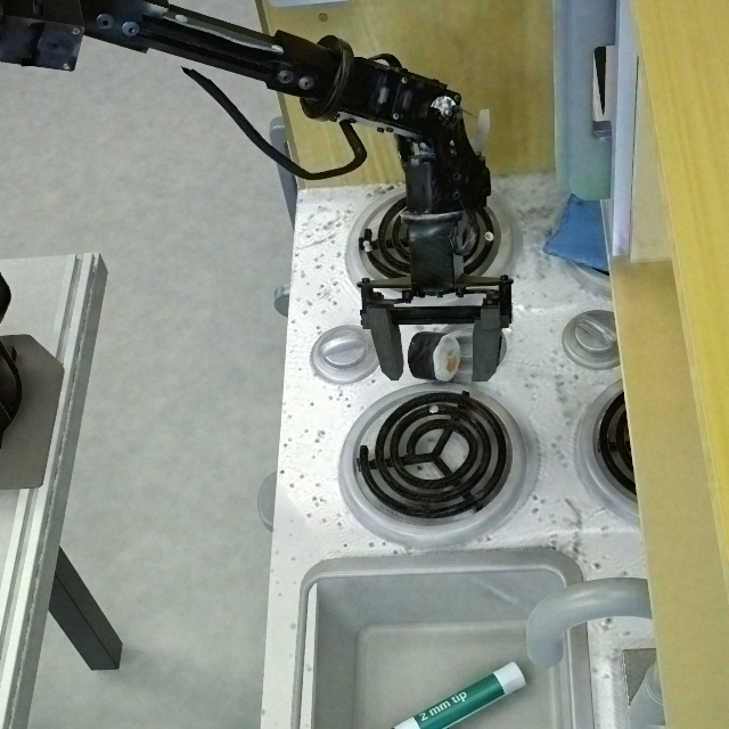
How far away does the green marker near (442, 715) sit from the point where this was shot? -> 0.867m
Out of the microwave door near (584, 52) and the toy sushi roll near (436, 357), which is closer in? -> the microwave door
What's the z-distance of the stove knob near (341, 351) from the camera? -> 0.983m
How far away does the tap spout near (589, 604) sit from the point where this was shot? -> 0.642m
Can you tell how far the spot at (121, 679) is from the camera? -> 1.521m
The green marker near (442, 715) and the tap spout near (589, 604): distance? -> 0.260m
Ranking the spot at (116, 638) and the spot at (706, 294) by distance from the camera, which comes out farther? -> the spot at (116, 638)
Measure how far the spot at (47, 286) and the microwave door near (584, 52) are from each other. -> 0.534m
